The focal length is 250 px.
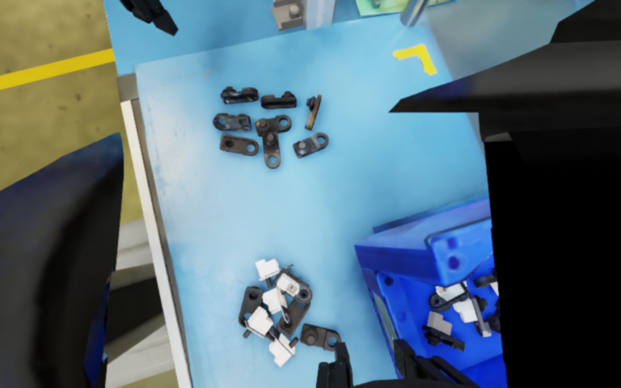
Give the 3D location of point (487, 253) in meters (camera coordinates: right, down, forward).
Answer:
(0.098, 0.033, 0.135)

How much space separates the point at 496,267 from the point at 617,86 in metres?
0.015

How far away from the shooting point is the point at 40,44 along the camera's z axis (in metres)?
1.199

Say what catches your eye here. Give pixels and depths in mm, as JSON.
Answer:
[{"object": "black bracket", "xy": [317, 339], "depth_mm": 277}, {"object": "white connector", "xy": [280, 352], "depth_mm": 272}]

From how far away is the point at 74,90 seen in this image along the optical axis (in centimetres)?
117.4

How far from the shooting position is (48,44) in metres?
1.202

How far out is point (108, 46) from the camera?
1217 mm

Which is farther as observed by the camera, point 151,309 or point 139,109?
point 151,309

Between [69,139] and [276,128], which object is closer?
[276,128]

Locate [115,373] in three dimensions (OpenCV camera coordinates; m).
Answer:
(-0.586, 0.537, 0.738)

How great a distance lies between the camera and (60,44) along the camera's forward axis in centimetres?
120.6

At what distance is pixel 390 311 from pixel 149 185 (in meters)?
0.308

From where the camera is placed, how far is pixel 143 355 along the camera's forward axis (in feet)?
2.456

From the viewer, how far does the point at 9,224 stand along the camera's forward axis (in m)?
0.012

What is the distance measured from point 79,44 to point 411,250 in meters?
1.777

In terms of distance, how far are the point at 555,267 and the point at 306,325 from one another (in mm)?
311

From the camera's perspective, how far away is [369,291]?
0.239 meters

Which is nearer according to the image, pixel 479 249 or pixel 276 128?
pixel 479 249
